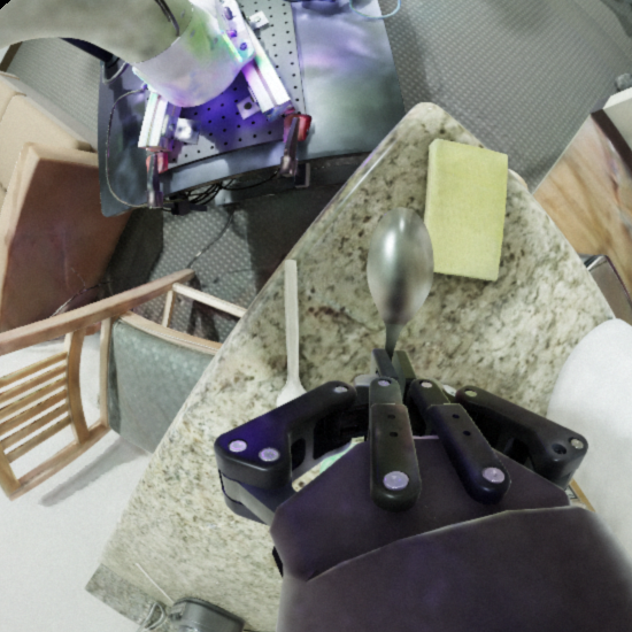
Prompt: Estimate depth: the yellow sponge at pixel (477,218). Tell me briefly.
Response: 230 millimetres.

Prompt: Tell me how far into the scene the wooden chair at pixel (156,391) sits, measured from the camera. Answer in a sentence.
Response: It's roughly 723 millimetres from the lens.

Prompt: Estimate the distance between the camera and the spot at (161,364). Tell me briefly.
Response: Estimated at 718 millimetres.

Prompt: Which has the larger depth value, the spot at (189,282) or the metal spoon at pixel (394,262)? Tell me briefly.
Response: The spot at (189,282).

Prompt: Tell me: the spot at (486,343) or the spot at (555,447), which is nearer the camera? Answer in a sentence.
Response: That would be the spot at (555,447).

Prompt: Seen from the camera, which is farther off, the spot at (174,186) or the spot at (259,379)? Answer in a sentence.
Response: The spot at (174,186), it's more distant.

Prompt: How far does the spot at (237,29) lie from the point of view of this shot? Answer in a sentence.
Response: That's 340 millimetres.

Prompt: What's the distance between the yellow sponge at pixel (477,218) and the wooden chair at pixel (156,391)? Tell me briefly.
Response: Around 782 millimetres, point to point.

